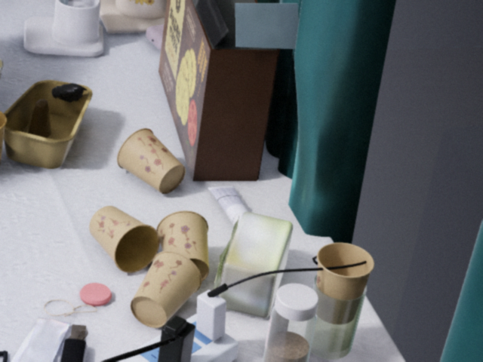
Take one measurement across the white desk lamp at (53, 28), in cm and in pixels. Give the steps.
Actual span ≈ 13.4 cm
Opposite edges: (24, 28), (102, 28)
Span in pixels = 102 − 24 = 78 px
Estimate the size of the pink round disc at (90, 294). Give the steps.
Actual span ≈ 4.1 cm
Opposite edges: (79, 294), (111, 294)
Span in pixels = 111 − 79 = 32 px
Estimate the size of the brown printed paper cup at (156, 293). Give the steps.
Actual span ≈ 10.1 cm
Opposite edges: (134, 316), (190, 259)
Span in pixels = √((190 − 134)² + (316 − 259)²) = 80 px
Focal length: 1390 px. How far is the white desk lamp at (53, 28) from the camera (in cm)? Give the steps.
Distance = focal length × actual span ÷ span in pixels = 1390 × 13.4 ÷ 78 = 238.8 cm
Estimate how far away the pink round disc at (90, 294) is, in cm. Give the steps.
Distance = focal length × actual span ÷ span in pixels = 1390 × 4.1 ÷ 32 = 178.1 cm
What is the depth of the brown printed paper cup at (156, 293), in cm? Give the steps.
Distance = focal length × actual span ÷ span in pixels = 1390 × 10.1 ÷ 80 = 175.5 cm
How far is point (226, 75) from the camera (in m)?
1.96
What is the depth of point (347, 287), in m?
1.69
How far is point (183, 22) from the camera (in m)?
2.11
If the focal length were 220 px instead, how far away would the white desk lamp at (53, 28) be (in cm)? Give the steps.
Distance = focal length × actual span ÷ span in pixels = 220 × 13.4 ÷ 78 = 37.8 cm
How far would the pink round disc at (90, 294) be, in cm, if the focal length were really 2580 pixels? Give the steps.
Distance = focal length × actual span ÷ span in pixels = 2580 × 4.1 ÷ 32 = 330.6 cm
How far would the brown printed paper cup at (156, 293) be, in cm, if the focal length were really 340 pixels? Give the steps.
Distance = focal length × actual span ÷ span in pixels = 340 × 10.1 ÷ 80 = 42.9 cm
